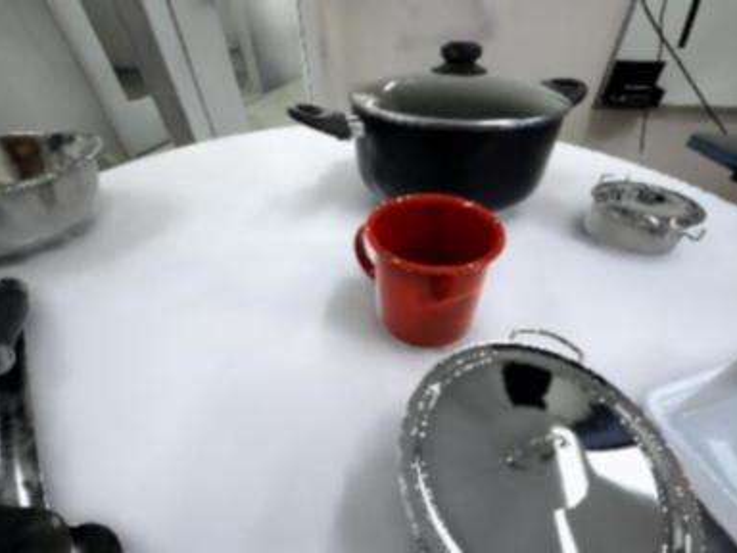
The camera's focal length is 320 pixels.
The spot at 440,244 has a depth from the camera of 25.9 cm.
The photo places the low steel pot seen at 655,244 at a depth of 28.8 cm.
The camera's distance to the steel bowl seen at 50,194 is greater than its distance to the red mug seen at 421,292 by 12.7 cm.
